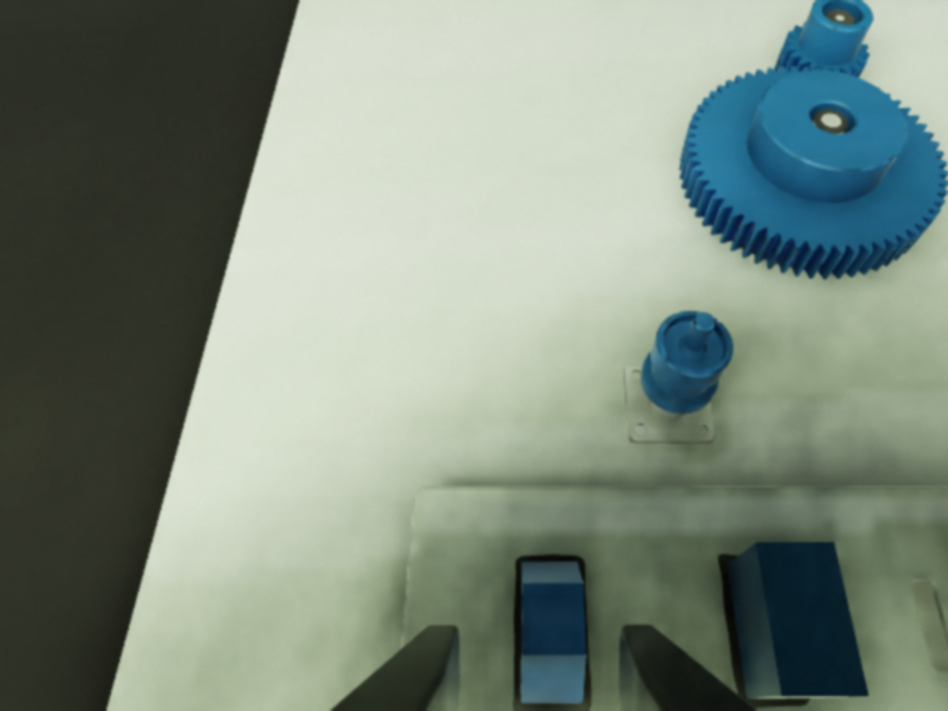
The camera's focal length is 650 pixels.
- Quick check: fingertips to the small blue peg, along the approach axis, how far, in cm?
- 3.2 centimetres
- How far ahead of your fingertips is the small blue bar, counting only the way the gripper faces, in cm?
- 0.9 centimetres
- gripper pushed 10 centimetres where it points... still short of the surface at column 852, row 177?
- no
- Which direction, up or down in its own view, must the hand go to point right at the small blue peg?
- up
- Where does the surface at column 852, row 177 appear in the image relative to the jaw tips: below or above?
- above
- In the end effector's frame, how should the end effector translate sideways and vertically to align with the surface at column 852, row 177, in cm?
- 7.0 centimetres to the right; 7.1 centimetres up
